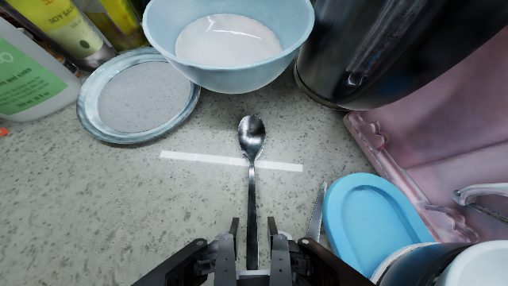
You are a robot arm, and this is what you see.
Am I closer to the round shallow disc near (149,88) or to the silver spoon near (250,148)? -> The silver spoon.
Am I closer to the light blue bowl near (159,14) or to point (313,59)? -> Point (313,59).
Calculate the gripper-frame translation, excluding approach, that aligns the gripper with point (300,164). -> Right by 0.065 meters, then up by 0.063 meters.
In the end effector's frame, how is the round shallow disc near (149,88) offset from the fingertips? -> Left by 0.178 meters, then up by 0.186 meters, then forward by 0.089 meters.
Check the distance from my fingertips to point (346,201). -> ~0.116 meters.
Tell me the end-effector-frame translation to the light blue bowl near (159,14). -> Left by 0.131 meters, then up by 0.271 meters, then forward by 0.039 meters.
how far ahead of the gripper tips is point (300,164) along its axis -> ~0.043 meters.
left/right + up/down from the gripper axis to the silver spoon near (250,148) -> Left by 0.005 meters, then up by 0.083 meters.
